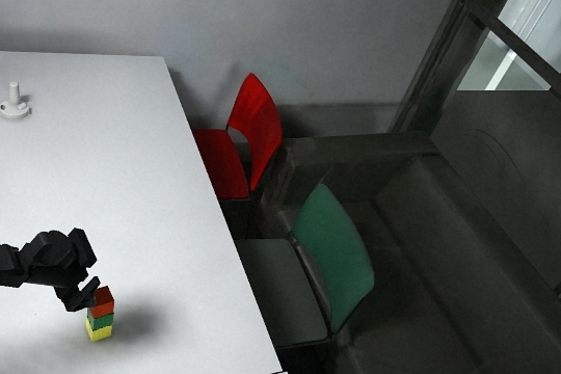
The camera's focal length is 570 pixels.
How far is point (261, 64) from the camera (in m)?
2.814
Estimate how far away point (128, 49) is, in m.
2.499
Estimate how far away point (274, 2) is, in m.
2.585
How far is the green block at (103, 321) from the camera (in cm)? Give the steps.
Real size ≈ 6.2 cm
Opposite edges: (88, 318), (113, 323)
Size in pixels = √((113 - 88)² + (323 - 318)²) = 25 px
Depth = focal length × real size / size in pixels = 570 × 6.2 / 25 = 141.4 cm
